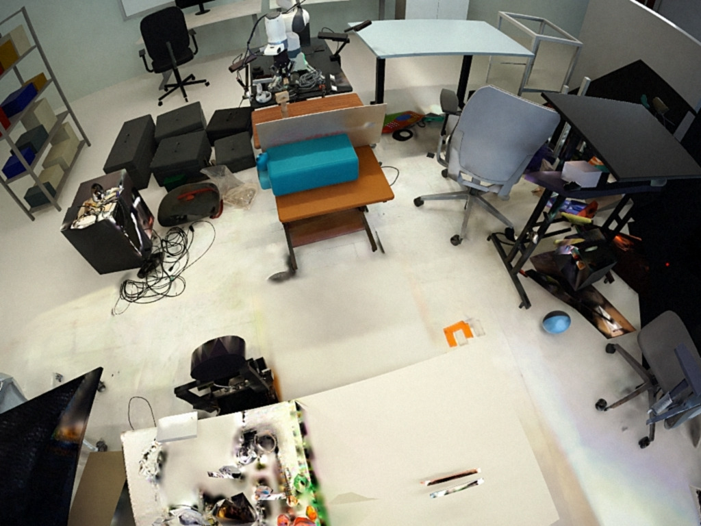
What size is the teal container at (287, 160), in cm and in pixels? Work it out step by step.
Physical size ≈ 45.9 cm
Edges: (258, 175), (355, 154)
Size in pixels = sqrt((355 - 258)^2 + (175 - 154)^2) = 99 px
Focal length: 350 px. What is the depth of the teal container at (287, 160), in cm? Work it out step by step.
Distance = focal length * physical size / size in pixels = 350 * 45.9 / 99 = 162.3 cm
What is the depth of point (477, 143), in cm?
159.4
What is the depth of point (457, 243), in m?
2.104
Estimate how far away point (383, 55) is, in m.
1.958
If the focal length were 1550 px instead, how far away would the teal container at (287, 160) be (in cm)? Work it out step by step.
Distance = focal length * physical size / size in pixels = 1550 * 45.9 / 99 = 718.6 cm
